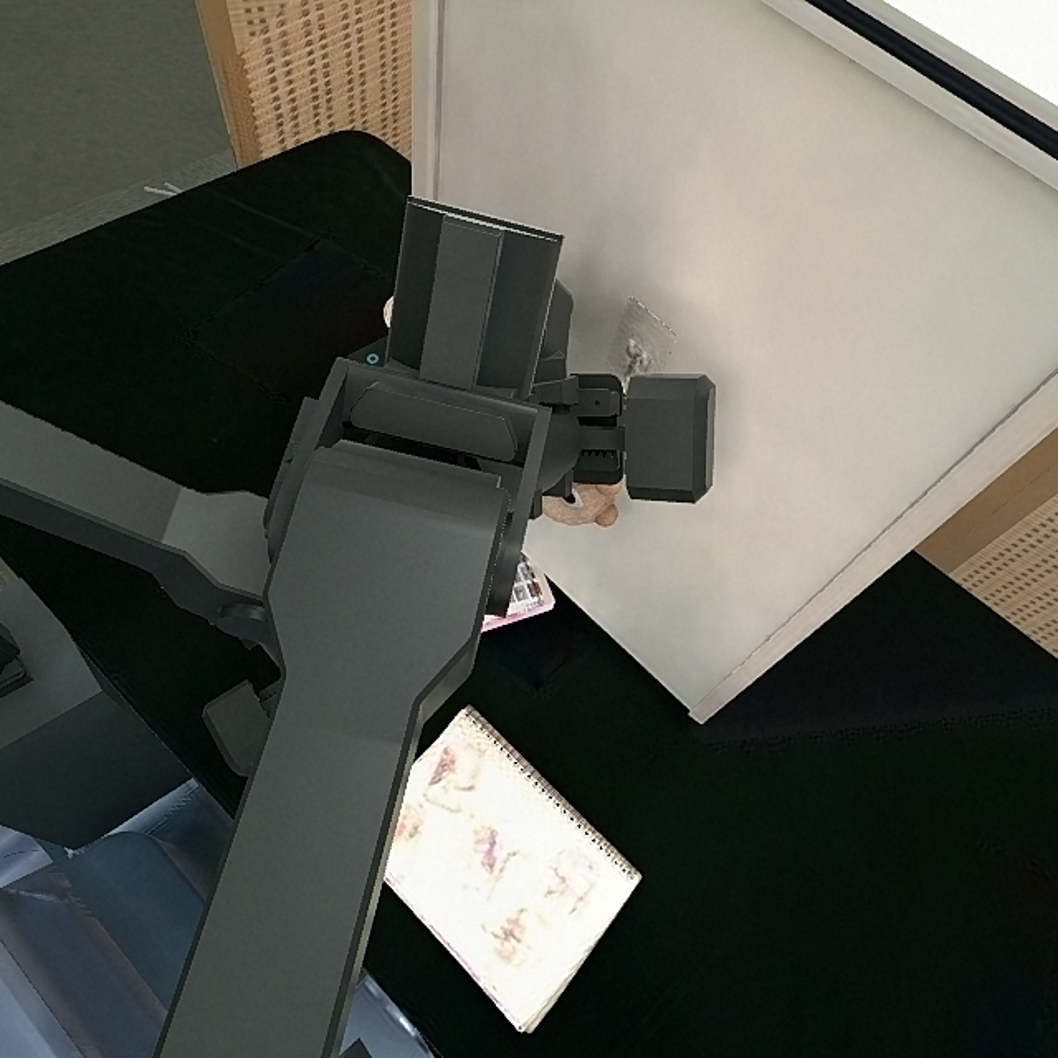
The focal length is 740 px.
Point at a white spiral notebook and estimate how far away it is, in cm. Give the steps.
Pixel: (480, 891)
Edge pixels: (434, 933), (565, 800)
Apparent span = √((565 - 434)² + (933 - 800)²) = 187 px
Real span ≈ 14.9 cm
Depth = focal length × real span / apparent span = 740 × 14.9 / 187 = 59.0 cm
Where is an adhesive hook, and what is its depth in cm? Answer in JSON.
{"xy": [648, 352], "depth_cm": 43.4}
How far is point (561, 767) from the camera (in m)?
0.68
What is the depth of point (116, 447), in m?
0.76
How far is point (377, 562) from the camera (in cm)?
21.3
